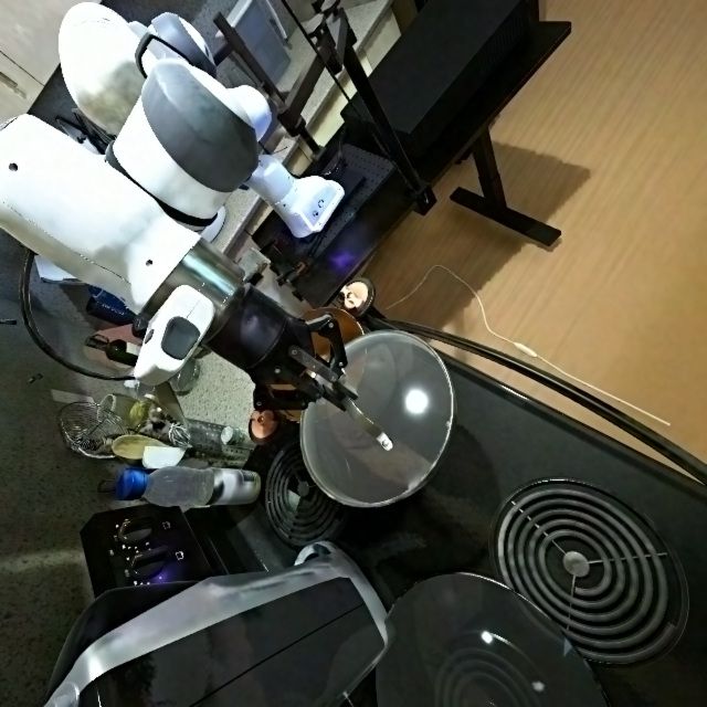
Q1. How far into the scene is the spot at pixel (69, 264), counting from the camera? (in millimetres)
A1. roughly 240 millimetres

Q2. How far into the scene is the spot at pixel (524, 257), counting from the camera? (in millimetres)
A2. roughly 1583 millimetres

Q3. How far into the scene is the spot at pixel (567, 389), counting from the camera? (in millimetres)
A3. roughly 575 millimetres

Q4. How far into the scene is the clear plastic bottle @ (182, 486), counting from the camera? (in millimetres)
A4. roughly 593 millimetres

Q5. How far into the scene is the spot at pixel (572, 316), counting from the camera? (in millimetres)
A5. roughly 1391 millimetres

